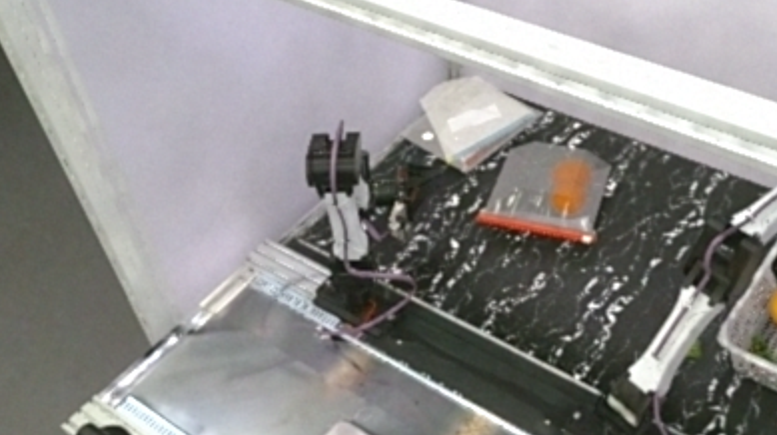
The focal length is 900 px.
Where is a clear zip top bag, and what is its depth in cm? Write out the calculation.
Pixel: (516, 192)
Opposite edges: (497, 178), (601, 199)
Size in pixels = √((601 - 497)² + (199 - 178)²) = 106 px
Real size ≈ 24.4 cm
Distance = focal length · real size / size in pixels = 900 · 24.4 / 106 = 207.2 cm
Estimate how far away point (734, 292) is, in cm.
143.8
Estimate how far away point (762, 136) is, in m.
0.71
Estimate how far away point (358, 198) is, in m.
1.80
